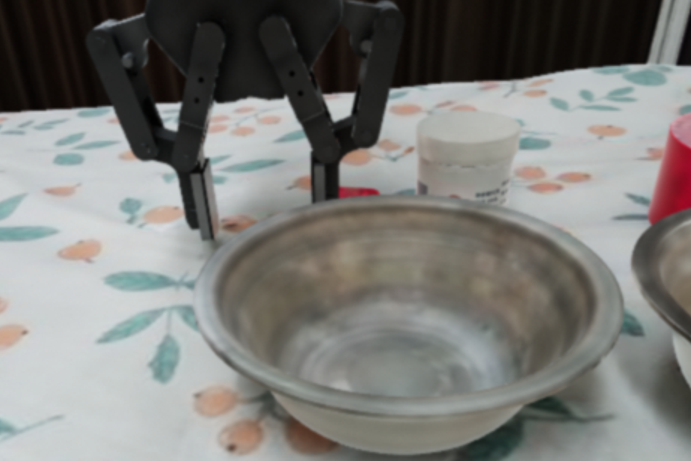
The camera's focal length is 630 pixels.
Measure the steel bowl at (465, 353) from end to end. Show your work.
True size: about 12.2 cm
Edges: (197, 324), (621, 324)
Size in the image = 621 - 197 = 424 px
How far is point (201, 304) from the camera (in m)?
0.200
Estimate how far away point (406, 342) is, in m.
0.251
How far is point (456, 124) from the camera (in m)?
0.316
